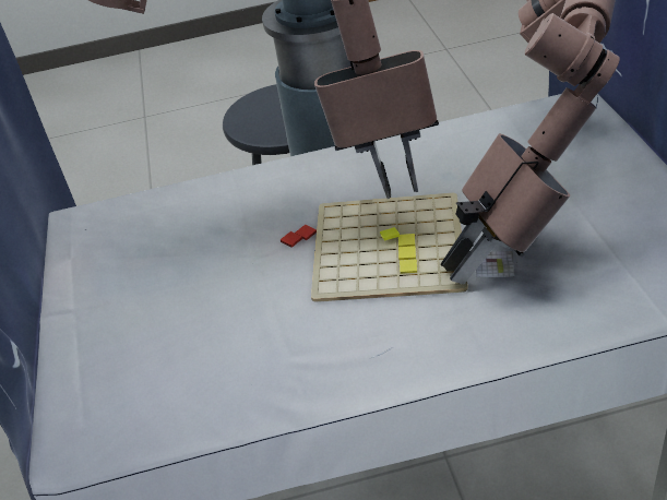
[request] Point [358, 213] is how far from the camera?
[reply] 52.3 in
[request] Can you tell if point [403, 467] is closer to the camera than point [116, 380]? (yes/no)
[reply] no
[request] How far from the camera would you say point [624, 272] is?
[reply] 45.7 in
[request] Report the depth value at the beige grid board at [366, 271].
[reply] 48.2 in
[request] How far is point [347, 309] from where the picture was taken?
[reply] 46.3 in
